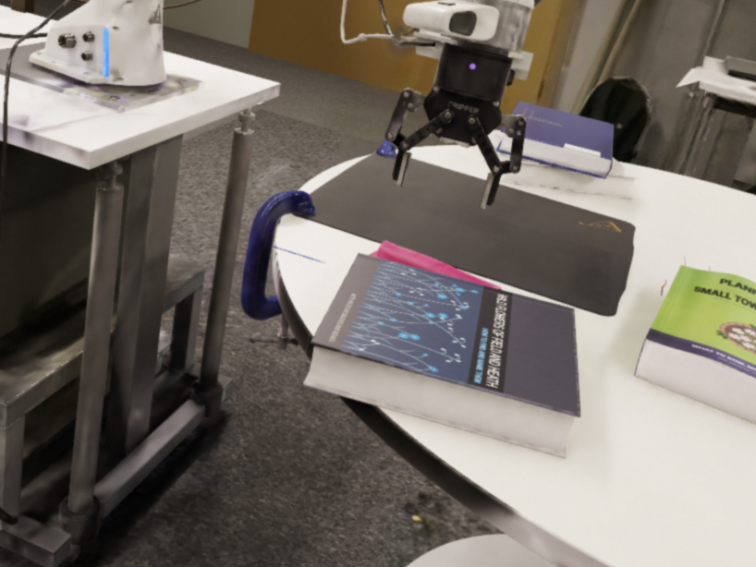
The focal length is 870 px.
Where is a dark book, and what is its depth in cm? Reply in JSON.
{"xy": [432, 319], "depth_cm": 83.1}
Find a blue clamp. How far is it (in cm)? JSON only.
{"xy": [253, 309], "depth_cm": 112.8}
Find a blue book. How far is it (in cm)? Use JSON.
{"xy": [593, 147], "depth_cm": 143.6}
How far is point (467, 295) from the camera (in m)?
0.895
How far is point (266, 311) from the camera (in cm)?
115.2
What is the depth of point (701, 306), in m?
0.987
